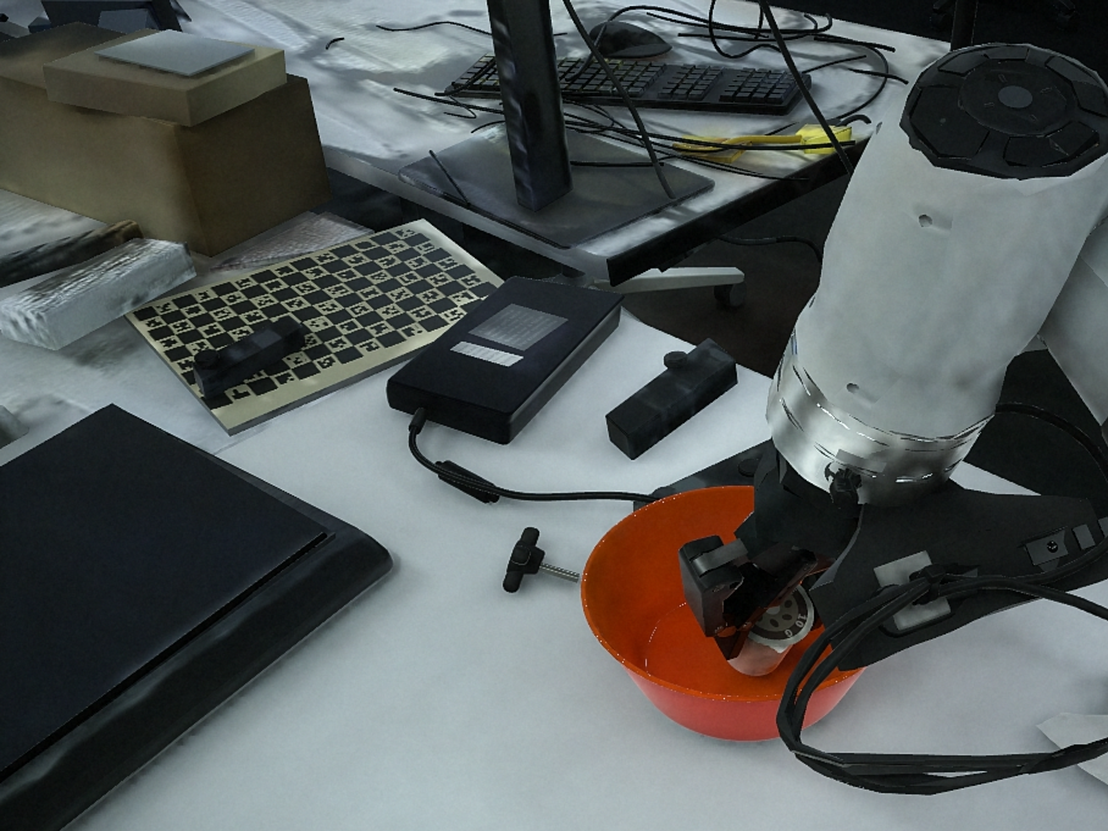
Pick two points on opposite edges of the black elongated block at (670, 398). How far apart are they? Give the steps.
Actual span ≈ 4.2 cm
Edges: (655, 377), (687, 420)
Apparent span = √((687 - 655)² + (420 - 377)²) = 54 px
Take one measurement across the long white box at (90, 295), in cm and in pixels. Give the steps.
Actual span ≈ 17.5 cm
Edges: (3, 337), (188, 250)
Apparent span = √((188 - 3)² + (337 - 250)²) = 204 px
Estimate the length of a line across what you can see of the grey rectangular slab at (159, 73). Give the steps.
Actual span ≈ 19.4 cm
Edges: (63, 57), (262, 92)
Apparent span = √((262 - 63)² + (92 - 57)²) = 202 px
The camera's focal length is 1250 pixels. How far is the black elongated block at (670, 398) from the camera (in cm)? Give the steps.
Distance from the camera = focal length · actual span / apparent span = 1250 · 4.2 / 54 = 97.2 cm
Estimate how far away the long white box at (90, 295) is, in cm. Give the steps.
Distance from the camera = focal length · actual span / apparent span = 1250 · 17.5 / 204 = 107.2 cm
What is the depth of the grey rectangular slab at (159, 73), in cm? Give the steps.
Distance from the camera = focal length · actual span / apparent span = 1250 · 19.4 / 202 = 120.0 cm
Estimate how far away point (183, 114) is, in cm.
113.0
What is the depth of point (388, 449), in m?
0.932
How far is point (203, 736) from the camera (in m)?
0.711
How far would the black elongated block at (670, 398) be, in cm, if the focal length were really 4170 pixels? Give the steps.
Distance from the camera = focal length · actual span / apparent span = 4170 · 4.2 / 54 = 324.3 cm
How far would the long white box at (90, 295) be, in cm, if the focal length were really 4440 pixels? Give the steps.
Distance from the camera = focal length · actual span / apparent span = 4440 · 17.5 / 204 = 380.9 cm
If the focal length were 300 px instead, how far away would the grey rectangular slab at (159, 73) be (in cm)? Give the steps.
Distance from the camera = focal length · actual span / apparent span = 300 · 19.4 / 202 = 28.8 cm
